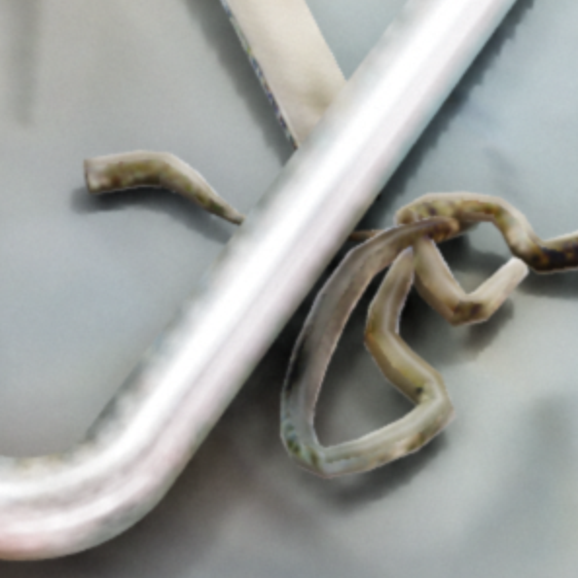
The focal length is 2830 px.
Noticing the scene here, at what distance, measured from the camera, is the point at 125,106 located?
18.45 inches

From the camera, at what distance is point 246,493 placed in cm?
41.8

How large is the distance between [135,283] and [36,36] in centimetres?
5.7

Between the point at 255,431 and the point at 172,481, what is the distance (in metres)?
0.024

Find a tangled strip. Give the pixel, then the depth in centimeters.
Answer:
(329, 316), 43.0 centimeters

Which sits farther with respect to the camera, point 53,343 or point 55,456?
point 53,343

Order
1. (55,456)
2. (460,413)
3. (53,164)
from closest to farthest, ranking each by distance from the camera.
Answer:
(55,456) → (460,413) → (53,164)

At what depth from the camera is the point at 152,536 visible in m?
0.413

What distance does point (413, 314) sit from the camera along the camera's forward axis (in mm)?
442

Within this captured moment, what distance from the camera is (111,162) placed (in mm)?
452

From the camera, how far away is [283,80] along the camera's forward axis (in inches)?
18.33

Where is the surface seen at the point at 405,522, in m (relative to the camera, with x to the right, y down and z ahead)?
(0.017, 0.034, 0.416)

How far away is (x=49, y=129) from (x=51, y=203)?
0.054 ft

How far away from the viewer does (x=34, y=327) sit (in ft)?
1.436

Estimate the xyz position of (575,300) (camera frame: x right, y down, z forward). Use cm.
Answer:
(4.5, 0.2, 44.4)

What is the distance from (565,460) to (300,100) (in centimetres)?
7.9

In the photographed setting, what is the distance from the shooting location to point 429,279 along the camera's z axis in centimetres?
43.6

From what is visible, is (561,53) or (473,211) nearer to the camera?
(473,211)
